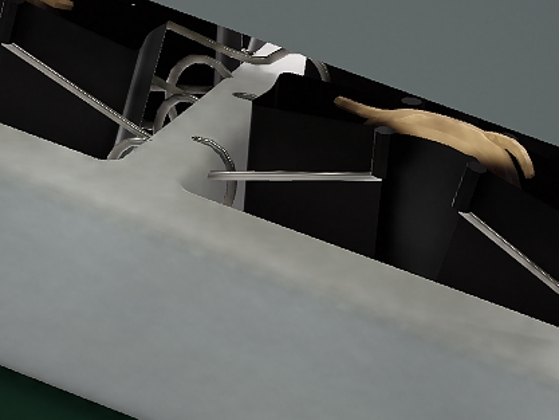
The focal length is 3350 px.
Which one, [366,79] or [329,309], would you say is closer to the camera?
[329,309]

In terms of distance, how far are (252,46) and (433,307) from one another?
0.15 metres

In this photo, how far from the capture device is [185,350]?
2.235 feet

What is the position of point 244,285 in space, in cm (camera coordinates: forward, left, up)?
(67.0, 0.7, -1.5)

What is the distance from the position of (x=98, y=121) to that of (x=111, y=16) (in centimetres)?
2.6

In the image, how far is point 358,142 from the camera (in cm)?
69.7

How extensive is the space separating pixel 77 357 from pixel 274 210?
5.3 cm

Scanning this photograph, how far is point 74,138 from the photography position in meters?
0.72

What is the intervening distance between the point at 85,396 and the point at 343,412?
5.9 centimetres

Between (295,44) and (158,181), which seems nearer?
(295,44)

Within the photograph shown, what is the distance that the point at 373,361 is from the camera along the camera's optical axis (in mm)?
665

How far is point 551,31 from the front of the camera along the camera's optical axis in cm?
35.6

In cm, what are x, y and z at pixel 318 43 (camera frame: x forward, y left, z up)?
(36.8, -0.4, 1.8)

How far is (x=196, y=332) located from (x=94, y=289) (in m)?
0.02

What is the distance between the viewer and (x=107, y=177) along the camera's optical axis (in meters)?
0.69

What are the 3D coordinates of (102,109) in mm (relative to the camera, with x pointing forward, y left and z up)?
(717, 38, 22)

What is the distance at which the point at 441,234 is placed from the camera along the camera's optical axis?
2.303ft

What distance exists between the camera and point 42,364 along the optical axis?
69.7cm

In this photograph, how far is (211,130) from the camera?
0.72 meters

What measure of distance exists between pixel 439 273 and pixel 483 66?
34.1cm

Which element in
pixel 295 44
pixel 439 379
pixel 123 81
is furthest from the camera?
pixel 123 81

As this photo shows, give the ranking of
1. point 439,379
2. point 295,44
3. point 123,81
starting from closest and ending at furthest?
point 295,44 → point 439,379 → point 123,81

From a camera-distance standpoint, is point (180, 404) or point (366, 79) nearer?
point (180, 404)
